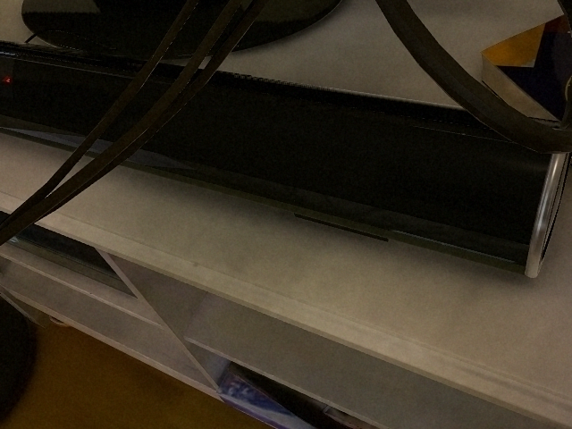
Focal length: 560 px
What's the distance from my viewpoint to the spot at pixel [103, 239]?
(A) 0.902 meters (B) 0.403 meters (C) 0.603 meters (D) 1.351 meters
(B) 0.403 meters
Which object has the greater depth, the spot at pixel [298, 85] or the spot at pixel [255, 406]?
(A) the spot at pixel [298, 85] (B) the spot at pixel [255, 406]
(B) the spot at pixel [255, 406]
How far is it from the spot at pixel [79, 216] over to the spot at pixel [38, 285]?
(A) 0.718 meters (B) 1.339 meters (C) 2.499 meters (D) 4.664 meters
(A) 0.718 meters
